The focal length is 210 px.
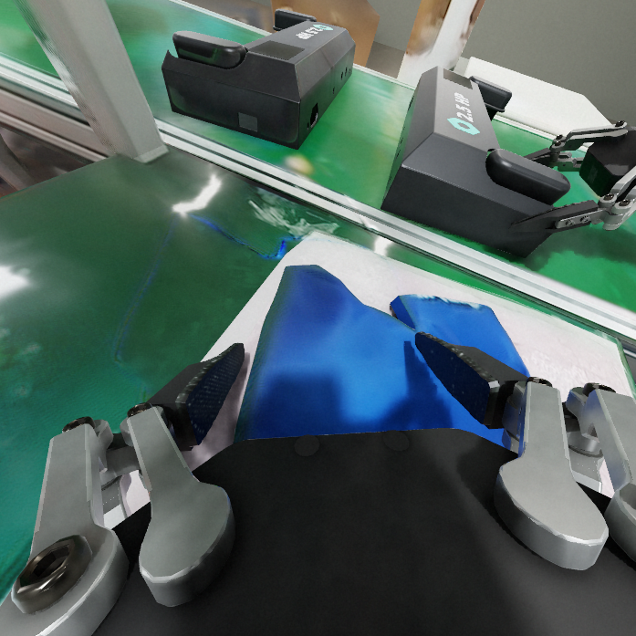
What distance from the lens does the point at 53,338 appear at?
5.62 inches

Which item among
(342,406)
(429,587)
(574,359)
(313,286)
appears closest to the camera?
(429,587)

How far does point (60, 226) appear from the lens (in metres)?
0.19

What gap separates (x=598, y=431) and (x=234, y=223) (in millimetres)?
261

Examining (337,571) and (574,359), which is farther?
(574,359)

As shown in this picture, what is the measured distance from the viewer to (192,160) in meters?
0.26

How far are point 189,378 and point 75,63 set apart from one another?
0.31 meters

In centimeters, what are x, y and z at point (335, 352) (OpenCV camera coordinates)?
(1.0, 2.1, 12.4)

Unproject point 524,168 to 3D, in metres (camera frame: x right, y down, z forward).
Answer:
(0.220, -0.159, 0.219)

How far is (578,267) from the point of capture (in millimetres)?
272

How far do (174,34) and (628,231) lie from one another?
749 millimetres

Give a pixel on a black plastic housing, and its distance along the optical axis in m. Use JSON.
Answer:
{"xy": [475, 209], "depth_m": 0.239}

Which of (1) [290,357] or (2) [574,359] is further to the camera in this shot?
(2) [574,359]

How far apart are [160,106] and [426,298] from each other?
469 mm

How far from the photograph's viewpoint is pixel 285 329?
0.13 meters

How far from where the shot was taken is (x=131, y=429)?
0.157ft

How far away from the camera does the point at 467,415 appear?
121 millimetres

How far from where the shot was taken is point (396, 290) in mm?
185
